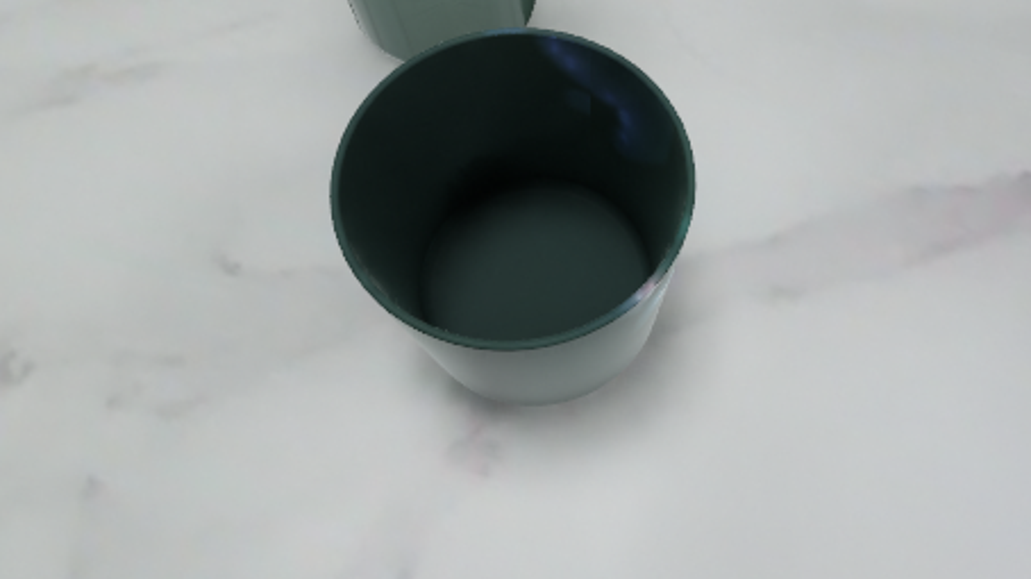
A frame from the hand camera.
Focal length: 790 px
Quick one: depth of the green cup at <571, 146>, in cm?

26.8 centimetres

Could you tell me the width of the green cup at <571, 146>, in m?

0.101 metres

